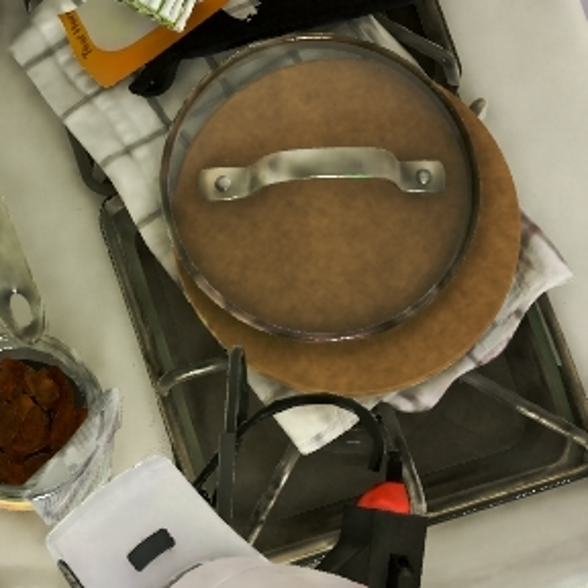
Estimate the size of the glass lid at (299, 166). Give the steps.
Real size: about 16.4 cm
Opposite edges: (208, 75), (432, 300)
Size in pixels = sqrt((432 - 208)^2 + (300 - 75)^2) = 317 px
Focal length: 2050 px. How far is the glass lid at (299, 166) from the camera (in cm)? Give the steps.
Depth = focal length * real size / size in pixels = 2050 * 16.4 / 317 = 106.1 cm
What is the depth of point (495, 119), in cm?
112.8
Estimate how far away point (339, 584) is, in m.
0.74
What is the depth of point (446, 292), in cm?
105.1
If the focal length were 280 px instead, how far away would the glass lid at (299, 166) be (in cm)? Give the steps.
Depth = focal length * real size / size in pixels = 280 * 16.4 / 317 = 14.5 cm
